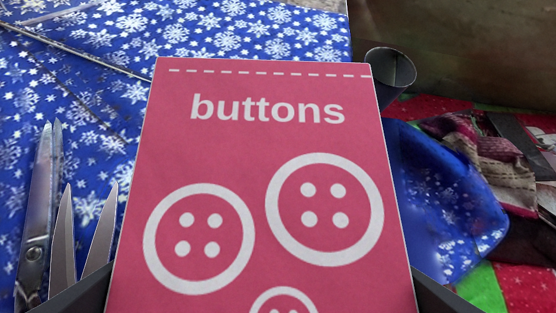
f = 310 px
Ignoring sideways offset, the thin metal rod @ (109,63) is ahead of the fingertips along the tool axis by 7 inches.
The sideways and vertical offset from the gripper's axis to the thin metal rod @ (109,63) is 5 inches left and 2 inches up.
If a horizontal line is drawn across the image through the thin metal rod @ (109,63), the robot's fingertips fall below it.
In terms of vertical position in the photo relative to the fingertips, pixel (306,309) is further down.
